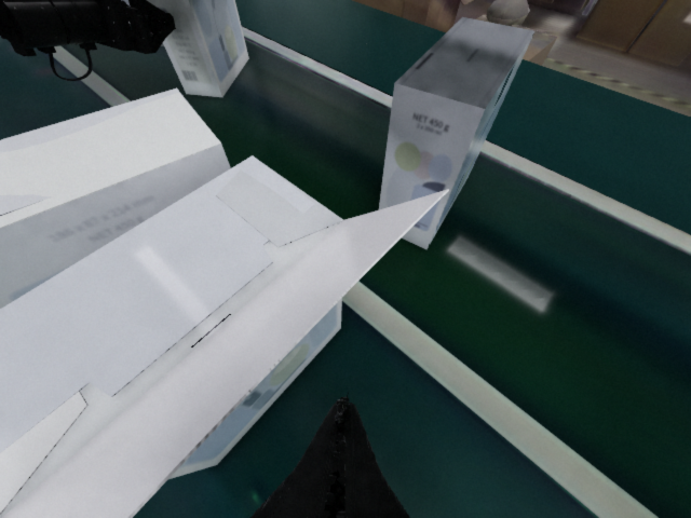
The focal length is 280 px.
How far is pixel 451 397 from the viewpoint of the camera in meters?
0.314

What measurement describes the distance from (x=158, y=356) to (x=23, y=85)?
941mm

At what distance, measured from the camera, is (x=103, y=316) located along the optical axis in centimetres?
13.5

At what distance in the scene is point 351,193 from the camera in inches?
18.95

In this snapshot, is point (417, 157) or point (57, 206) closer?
point (57, 206)

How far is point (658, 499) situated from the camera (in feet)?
0.897

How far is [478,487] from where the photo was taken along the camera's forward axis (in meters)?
0.273

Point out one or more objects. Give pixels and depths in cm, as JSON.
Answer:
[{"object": "white carton", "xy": [127, 364], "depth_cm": 12.4}]

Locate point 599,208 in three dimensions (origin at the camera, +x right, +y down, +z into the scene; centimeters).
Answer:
(42.3, -8.4, 46.4)

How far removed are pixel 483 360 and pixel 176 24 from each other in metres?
0.765

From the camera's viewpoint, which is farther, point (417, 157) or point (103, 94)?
point (103, 94)

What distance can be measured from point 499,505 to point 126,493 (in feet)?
1.108

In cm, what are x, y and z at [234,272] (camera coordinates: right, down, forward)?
(-5.9, 0.7, 14.9)

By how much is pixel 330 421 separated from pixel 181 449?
35mm

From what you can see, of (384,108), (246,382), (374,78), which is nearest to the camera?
(246,382)

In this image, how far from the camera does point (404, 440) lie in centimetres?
29.2

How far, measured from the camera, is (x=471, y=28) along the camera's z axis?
1.077 feet

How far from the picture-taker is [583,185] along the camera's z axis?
494 mm
